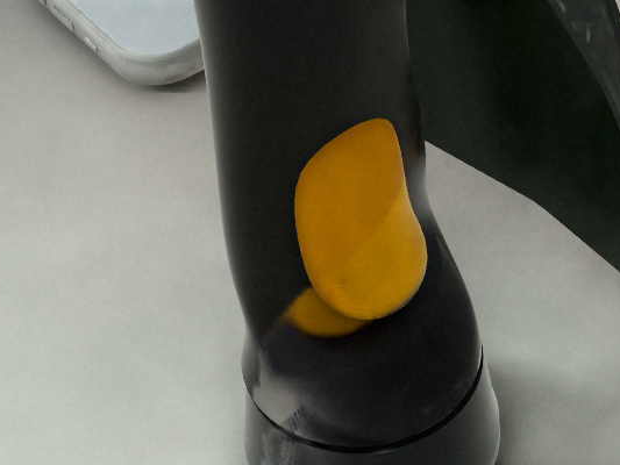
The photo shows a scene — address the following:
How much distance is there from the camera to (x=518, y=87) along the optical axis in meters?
0.303

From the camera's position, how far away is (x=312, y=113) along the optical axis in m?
0.263

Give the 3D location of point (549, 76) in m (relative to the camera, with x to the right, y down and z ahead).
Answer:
(0.039, -0.026, 0.297)

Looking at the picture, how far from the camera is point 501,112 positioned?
1.017 ft

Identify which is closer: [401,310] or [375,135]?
[375,135]

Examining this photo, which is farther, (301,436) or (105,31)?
(105,31)

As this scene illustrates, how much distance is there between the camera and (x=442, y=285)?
12.06 inches

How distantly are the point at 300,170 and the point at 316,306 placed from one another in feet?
0.104

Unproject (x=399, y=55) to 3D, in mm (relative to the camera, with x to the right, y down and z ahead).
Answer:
(13, -26, 270)

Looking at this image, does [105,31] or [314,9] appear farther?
[105,31]

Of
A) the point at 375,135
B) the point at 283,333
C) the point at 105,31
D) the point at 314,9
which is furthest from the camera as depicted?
the point at 105,31

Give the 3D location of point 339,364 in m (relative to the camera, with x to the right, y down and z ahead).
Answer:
(0.005, 0.022, 0.297)

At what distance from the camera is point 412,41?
1.008 feet

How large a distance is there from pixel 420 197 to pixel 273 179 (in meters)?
0.037

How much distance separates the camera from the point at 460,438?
30.6 centimetres

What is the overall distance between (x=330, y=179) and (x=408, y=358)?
42mm

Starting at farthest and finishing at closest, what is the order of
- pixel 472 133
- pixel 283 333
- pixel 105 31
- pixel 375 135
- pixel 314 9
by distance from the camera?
pixel 105 31, pixel 472 133, pixel 283 333, pixel 375 135, pixel 314 9

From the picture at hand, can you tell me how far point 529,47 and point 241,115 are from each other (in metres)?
0.056

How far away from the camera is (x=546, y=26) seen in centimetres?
28.9

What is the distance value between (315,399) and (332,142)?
0.049m

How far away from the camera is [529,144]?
1.027 feet

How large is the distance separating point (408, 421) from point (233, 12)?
0.082 metres

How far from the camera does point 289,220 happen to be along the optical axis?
279 millimetres
